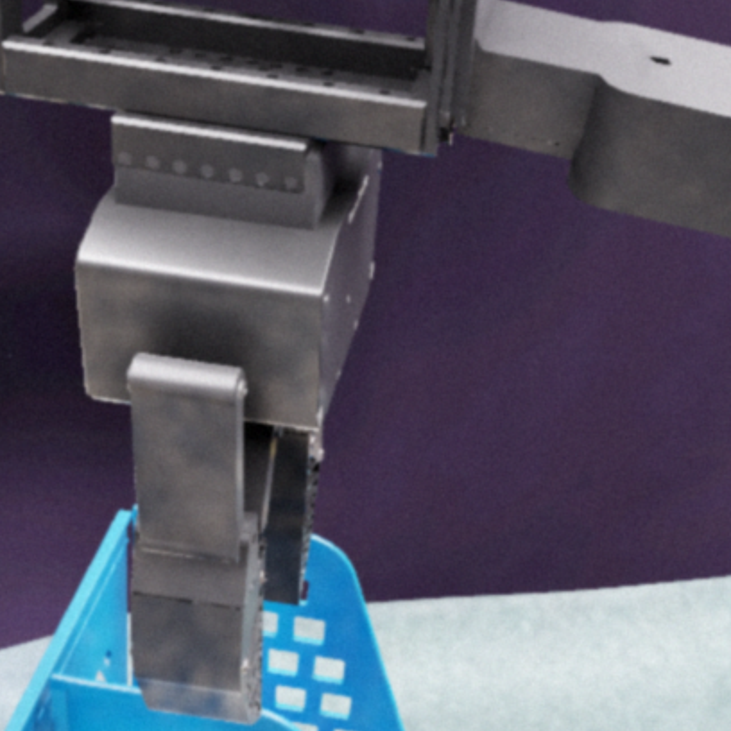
Where along the depth axis is point (294, 240), counting from the camera (cm)? Number only. 28.7
Less than 15 centimetres between the lens and point (266, 36)? Answer yes or no. No
distance from camera to point (183, 359) (cm)? Number only. 29.4
Would you say point (187, 405) lies more than 13 centimetres from where the camera is? Answer yes or no. Yes
